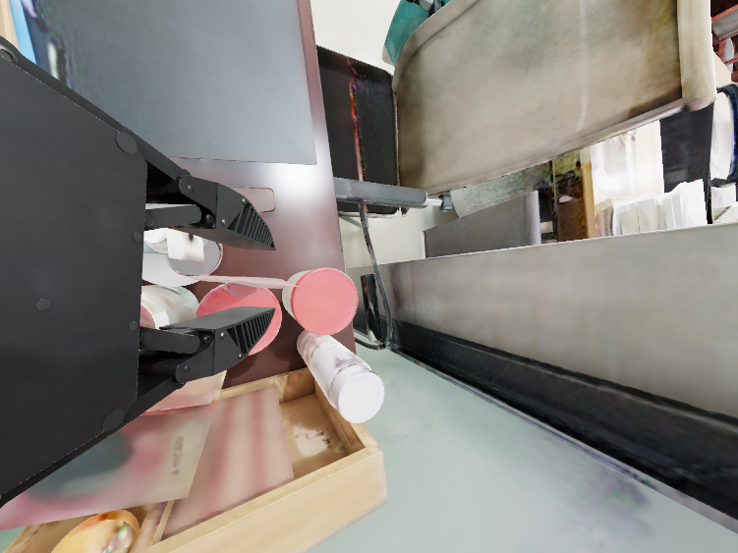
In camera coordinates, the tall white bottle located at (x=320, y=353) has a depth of 24.7 cm.
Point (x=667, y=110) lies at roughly 33.4 cm from the camera.
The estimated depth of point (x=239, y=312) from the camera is 15.0 cm.
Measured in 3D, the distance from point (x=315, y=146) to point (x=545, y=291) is 39.4 cm.
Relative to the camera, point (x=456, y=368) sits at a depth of 46.1 cm.
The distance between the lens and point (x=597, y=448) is 25.6 cm.
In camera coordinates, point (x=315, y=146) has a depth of 35.8 cm.
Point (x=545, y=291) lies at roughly 33.1 cm from the camera.
